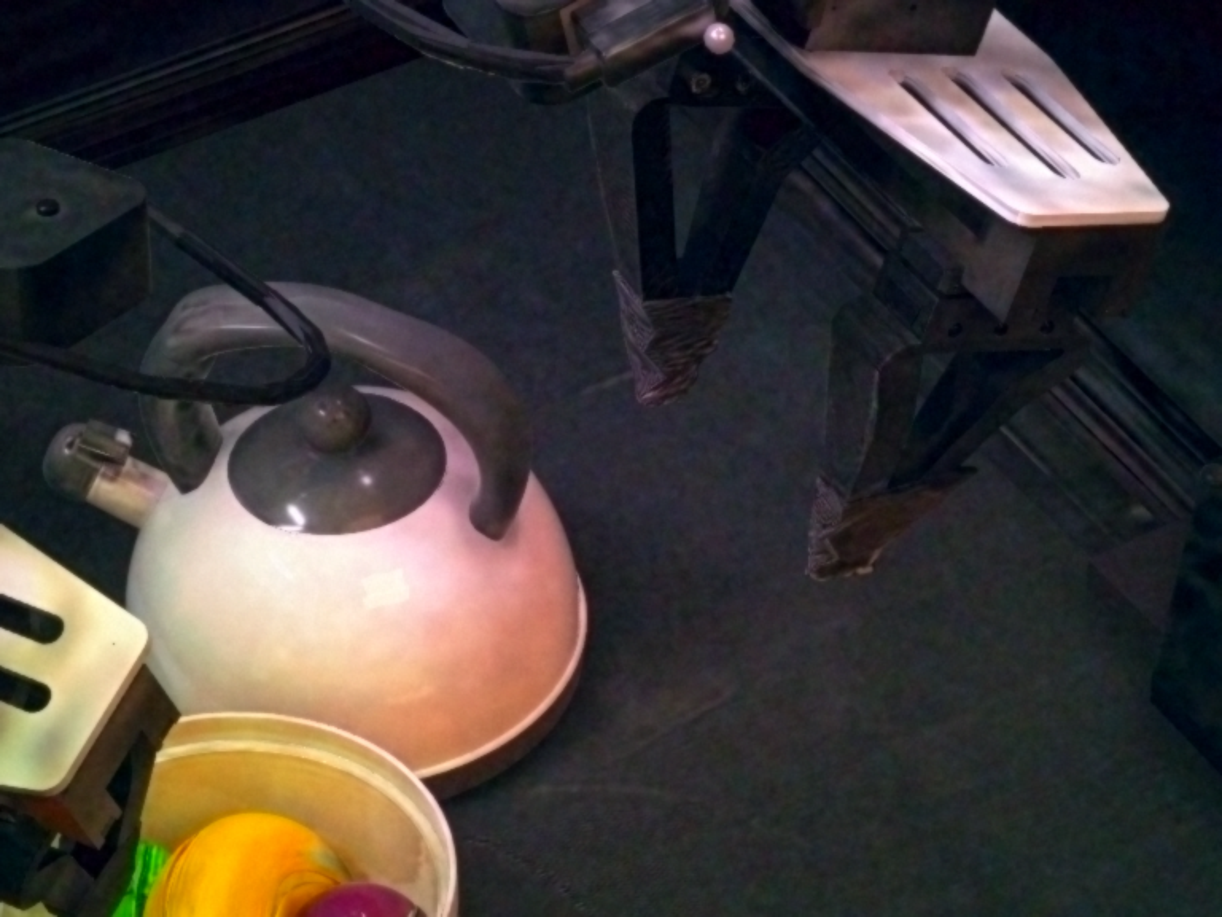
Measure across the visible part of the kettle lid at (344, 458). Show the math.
True size ≈ 5.6 cm
Edges: (245, 509), (426, 418)
Size in the image = √((426 − 245)² + (509 − 418)²) = 203 px
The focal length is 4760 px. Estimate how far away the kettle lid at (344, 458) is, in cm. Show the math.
Depth = focal length × true size / size in the image = 4760 × 5.6 / 203 = 131.3 cm
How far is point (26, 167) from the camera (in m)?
1.03
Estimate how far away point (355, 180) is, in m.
1.45
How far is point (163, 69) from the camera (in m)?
1.47
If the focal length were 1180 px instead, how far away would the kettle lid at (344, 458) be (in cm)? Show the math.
Depth = focal length × true size / size in the image = 1180 × 5.6 / 203 = 32.6 cm
